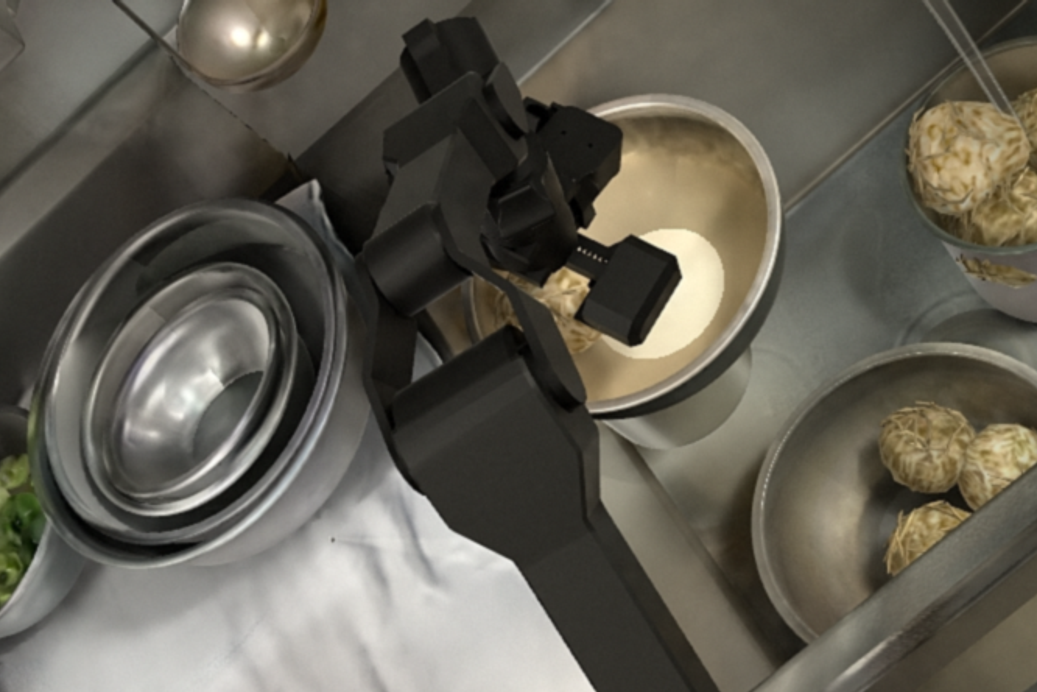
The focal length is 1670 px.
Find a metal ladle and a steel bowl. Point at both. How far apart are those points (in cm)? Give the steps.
Metal ladle: at (262, 53), depth ≈ 109.8 cm
Steel bowl: at (224, 496), depth ≈ 107.6 cm
Gap across the image ≈ 29.0 cm
Depth gap = 109.8 − 107.6 = 2.2 cm
Straight-line distance = √(gap across the image² + depth gap²) = √(29.0² + 2.2²) = 29.1 cm
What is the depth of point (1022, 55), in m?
1.174
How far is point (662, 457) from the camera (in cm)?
134.3
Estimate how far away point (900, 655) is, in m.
0.858
